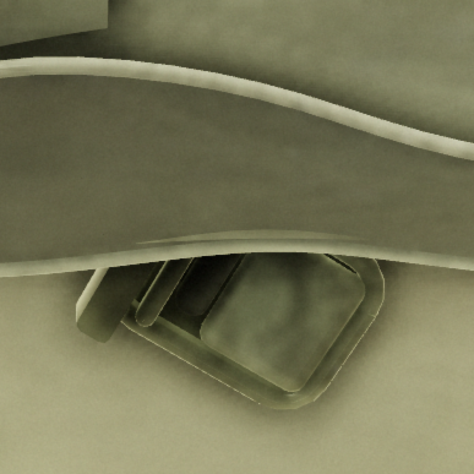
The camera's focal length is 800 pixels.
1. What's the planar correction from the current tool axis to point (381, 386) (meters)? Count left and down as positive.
-0.030, 0.021
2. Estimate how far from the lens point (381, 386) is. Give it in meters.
0.181
